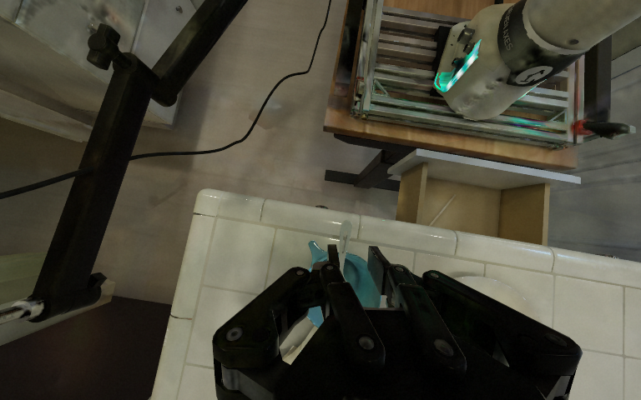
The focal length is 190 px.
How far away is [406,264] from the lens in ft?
0.975

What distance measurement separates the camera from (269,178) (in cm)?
124.6

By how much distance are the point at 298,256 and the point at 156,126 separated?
150.7 centimetres

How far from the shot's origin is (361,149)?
1.279 metres

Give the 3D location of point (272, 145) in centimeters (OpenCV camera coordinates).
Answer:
(-32.0, -36.5, 126.9)

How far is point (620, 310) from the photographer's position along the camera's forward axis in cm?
29.7

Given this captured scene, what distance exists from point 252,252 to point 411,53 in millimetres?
527

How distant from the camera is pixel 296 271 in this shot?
11.4cm

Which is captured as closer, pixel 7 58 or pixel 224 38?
pixel 7 58

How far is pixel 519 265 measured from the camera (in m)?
0.300

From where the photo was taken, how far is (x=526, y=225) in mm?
434

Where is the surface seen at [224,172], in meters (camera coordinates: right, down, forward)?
(-0.626, -0.183, 1.245)

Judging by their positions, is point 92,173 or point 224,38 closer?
point 92,173

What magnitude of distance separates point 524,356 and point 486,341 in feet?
0.094

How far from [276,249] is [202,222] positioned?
0.404 feet

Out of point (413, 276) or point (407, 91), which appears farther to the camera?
point (407, 91)

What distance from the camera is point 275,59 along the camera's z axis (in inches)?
52.39
